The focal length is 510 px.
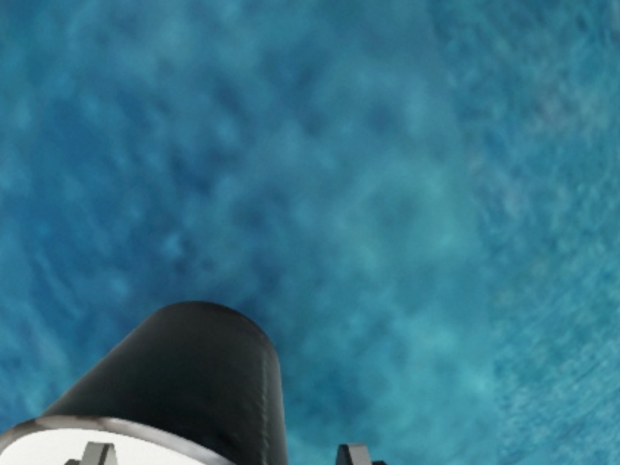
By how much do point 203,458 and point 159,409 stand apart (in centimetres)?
1.9

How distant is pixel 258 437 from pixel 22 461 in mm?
70

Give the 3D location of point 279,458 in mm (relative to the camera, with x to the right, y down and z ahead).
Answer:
(-7, 58, 123)

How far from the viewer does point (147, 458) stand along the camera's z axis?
0.174m

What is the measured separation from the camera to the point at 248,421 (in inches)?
4.75

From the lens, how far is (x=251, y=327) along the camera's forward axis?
0.582 feet

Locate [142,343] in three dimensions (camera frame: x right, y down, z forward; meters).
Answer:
(-0.049, 0.033, 0.142)

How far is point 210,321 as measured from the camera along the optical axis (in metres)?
0.164

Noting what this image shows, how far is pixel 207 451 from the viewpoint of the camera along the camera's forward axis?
0.307 ft

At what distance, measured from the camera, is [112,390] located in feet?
0.364

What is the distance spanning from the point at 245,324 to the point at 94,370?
60 millimetres

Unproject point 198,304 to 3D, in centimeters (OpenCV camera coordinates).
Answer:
(-4.0, 2.6, 17.8)

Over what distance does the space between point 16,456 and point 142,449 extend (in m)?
0.069

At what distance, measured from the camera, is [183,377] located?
0.123 meters

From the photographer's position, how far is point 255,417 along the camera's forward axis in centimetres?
12.6

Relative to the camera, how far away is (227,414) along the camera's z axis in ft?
0.383
